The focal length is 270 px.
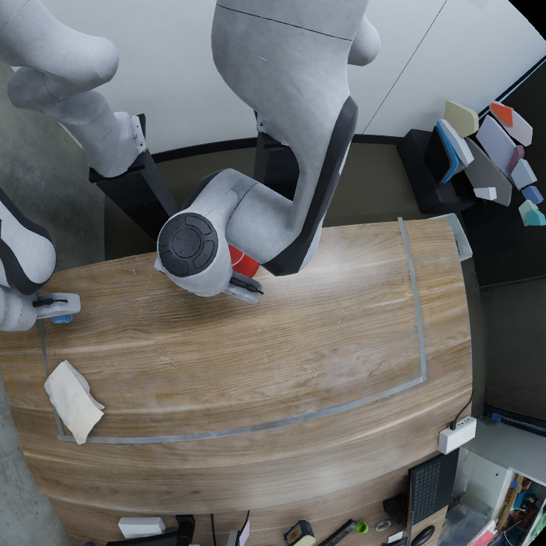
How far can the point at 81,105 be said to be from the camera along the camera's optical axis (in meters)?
0.376

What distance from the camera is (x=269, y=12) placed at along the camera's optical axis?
0.108 metres

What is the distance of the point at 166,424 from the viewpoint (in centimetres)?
53.3

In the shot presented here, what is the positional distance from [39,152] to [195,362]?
1133 millimetres

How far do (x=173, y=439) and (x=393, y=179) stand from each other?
1.987m

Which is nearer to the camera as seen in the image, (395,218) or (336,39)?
(336,39)

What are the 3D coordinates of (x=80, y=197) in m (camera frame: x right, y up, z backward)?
(-1.032, 0.429, -1.140)

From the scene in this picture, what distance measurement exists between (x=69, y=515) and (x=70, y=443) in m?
0.385

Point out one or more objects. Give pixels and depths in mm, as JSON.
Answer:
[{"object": "white power strip", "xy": [457, 434], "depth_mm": 577}, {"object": "black laptop", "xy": [440, 472], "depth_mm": 615}, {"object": "off-white cloth", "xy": [64, 377], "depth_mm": 493}, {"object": "white box", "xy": [134, 526], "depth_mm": 450}]

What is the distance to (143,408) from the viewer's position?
0.531m

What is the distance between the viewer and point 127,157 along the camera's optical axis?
0.583 meters

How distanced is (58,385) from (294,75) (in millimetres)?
778

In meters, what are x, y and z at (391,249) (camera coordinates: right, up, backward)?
(0.325, 0.065, -0.681)

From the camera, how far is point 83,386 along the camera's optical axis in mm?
507

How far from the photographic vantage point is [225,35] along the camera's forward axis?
0.132 metres

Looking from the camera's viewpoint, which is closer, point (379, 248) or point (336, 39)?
point (336, 39)

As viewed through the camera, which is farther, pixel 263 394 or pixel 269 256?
pixel 263 394

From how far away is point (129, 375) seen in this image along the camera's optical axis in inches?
21.27
